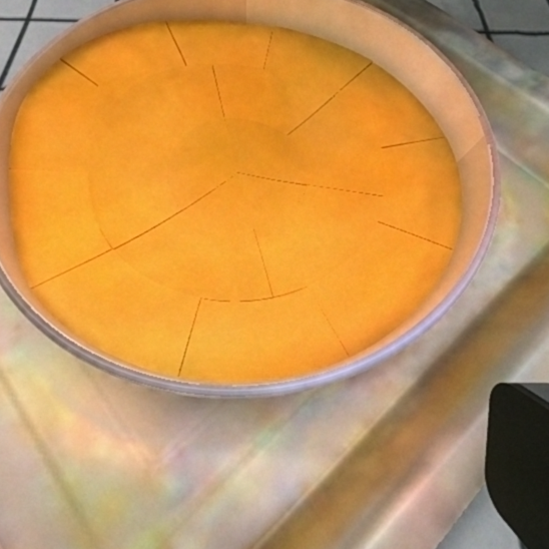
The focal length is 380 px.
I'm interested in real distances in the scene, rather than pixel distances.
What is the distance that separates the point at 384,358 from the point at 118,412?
0.085 meters

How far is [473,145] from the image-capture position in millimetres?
92

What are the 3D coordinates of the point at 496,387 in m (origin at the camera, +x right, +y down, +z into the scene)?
(0.036, 0.018, 0.067)

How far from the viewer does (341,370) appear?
0.066 m

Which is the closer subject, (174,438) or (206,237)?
(206,237)

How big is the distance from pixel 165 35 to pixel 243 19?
0.084 feet

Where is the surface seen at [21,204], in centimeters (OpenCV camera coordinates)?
(-6.0, -1.6, 8.5)

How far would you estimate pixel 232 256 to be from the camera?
0.291 feet

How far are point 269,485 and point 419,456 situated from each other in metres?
0.041

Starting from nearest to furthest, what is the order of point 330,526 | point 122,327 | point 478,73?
point 122,327
point 330,526
point 478,73

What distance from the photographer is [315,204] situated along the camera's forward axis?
0.312 ft

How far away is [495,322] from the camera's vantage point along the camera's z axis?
0.131m

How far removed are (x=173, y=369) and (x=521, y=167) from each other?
156mm

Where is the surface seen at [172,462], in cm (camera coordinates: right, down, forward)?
(-2.9, 5.3, 11.2)

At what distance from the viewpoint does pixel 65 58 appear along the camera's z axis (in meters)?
0.096

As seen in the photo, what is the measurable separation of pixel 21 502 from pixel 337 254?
109 mm

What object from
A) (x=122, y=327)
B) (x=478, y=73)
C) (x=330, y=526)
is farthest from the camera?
(x=478, y=73)

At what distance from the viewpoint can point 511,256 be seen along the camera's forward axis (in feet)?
0.474

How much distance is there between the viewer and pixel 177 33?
0.110 metres

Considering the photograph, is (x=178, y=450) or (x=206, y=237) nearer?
(x=206, y=237)

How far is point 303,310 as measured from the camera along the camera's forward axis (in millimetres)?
82

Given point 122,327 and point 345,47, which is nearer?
point 122,327

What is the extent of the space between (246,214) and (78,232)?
0.131 feet
